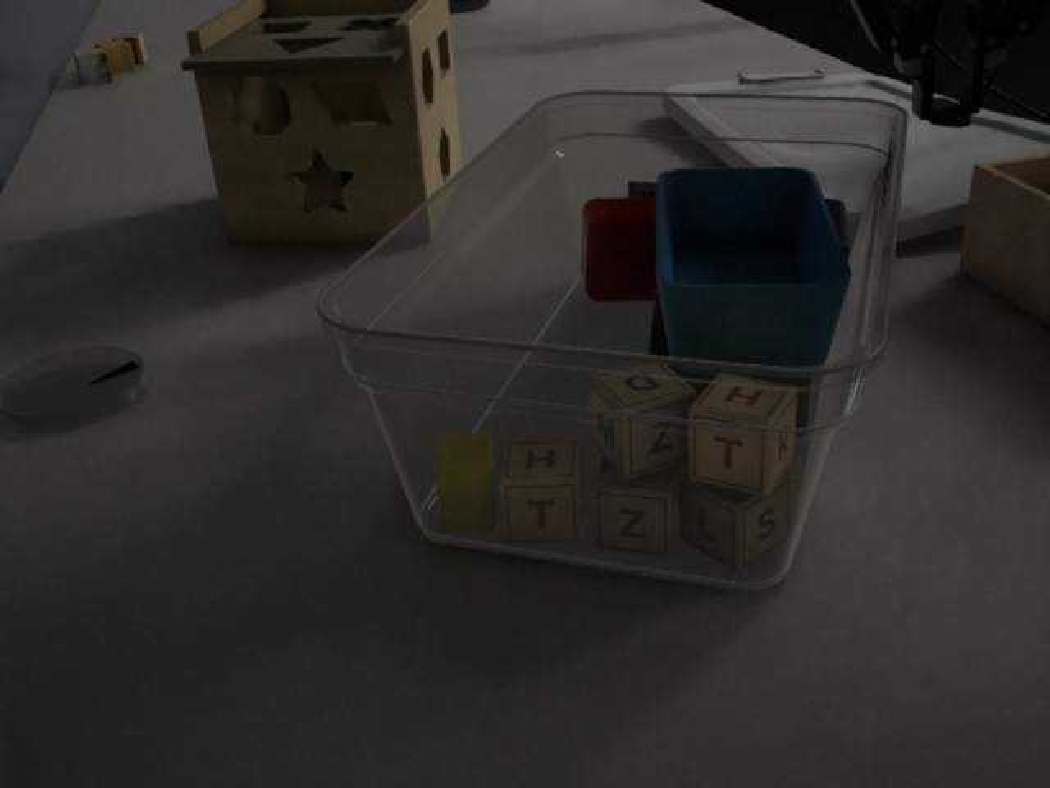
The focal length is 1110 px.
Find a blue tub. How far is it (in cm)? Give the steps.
Pixel: (770, 296)
Edges: (656, 267), (849, 267)
Span in pixels = 849 − 656 = 193 px
True span ≈ 7.8 cm
Distance = focal length × true span ÷ span in pixels = 1110 × 7.8 ÷ 193 = 44.9 cm
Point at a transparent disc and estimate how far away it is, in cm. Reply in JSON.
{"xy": [110, 381], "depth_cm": 57.6}
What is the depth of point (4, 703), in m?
0.376
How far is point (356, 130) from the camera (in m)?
0.693
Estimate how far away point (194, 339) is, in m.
0.618
